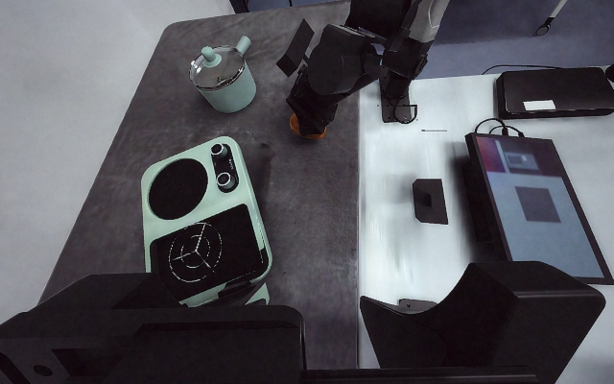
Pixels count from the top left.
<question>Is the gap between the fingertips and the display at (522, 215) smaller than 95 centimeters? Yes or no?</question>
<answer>Yes</answer>
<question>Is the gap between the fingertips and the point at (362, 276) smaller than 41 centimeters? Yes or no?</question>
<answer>Yes</answer>
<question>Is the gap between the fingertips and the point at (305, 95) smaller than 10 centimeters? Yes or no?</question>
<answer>No</answer>
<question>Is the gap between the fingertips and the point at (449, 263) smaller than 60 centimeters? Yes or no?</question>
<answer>Yes</answer>
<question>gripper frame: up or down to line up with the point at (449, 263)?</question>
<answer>Down</answer>
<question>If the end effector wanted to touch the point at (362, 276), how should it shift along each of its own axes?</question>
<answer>10.8 centimeters right / 15.1 centimeters down / 18.6 centimeters forward</answer>
